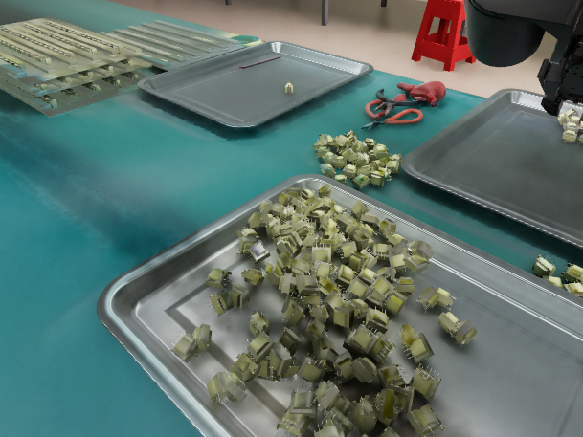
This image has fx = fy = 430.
In this photo, of the spot at column 261, row 328 and the steel tray at pixel column 563, row 178, the one closer to the camera is the spot at column 261, row 328.
For the spot at column 157, row 180 versus the spot at column 481, row 394, the deeper object is the spot at column 157, row 180.
As the crow flies, the steel tray at pixel column 563, row 178 to the spot at column 29, row 32 is 96.0 cm.
Of the spot at column 300, row 344 and the spot at column 79, row 48, the lower depth value goes to the spot at column 300, row 344.
Depth comparison of the spot at column 29, row 32 and the spot at column 79, row 407: the farther is the spot at column 29, row 32.
The real-world distance between the spot at column 481, row 394 and the spot at column 157, row 180 is approximately 42.3 cm.
